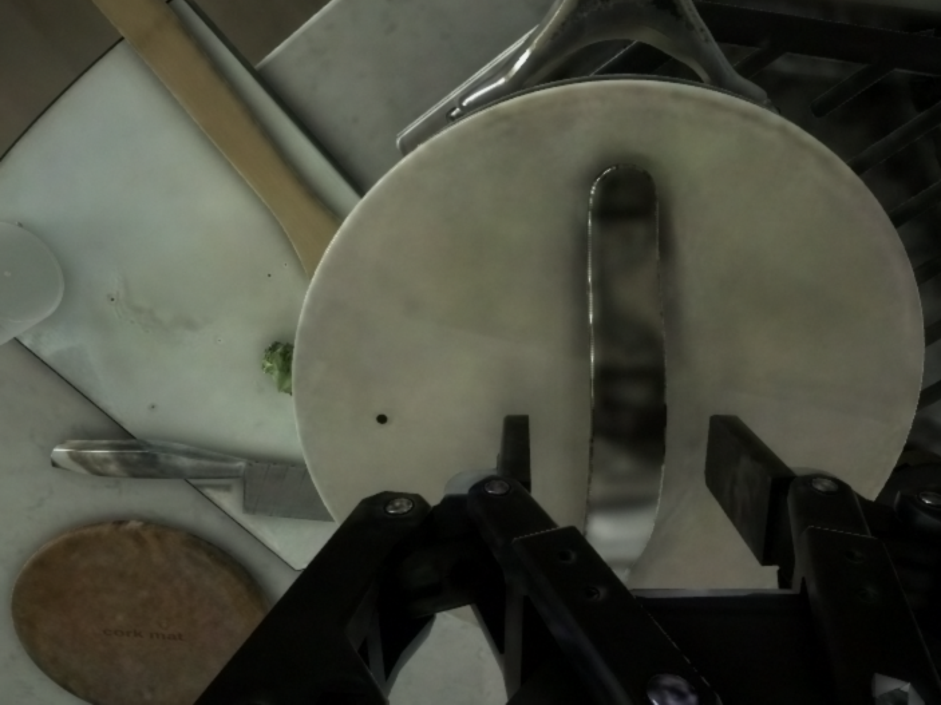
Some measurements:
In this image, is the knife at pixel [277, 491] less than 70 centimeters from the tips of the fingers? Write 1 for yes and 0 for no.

1

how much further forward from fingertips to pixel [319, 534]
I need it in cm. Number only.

20.5

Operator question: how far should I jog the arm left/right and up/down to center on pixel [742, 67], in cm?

right 7.7, up 11.6

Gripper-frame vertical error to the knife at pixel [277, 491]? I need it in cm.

down 13.0

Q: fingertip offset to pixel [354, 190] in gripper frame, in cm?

left 11.1, up 6.0, forward 18.1

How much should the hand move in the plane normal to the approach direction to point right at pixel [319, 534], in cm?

left 15.5, down 16.8

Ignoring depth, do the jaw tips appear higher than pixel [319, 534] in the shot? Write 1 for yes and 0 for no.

1

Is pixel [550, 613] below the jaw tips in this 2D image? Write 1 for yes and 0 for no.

1

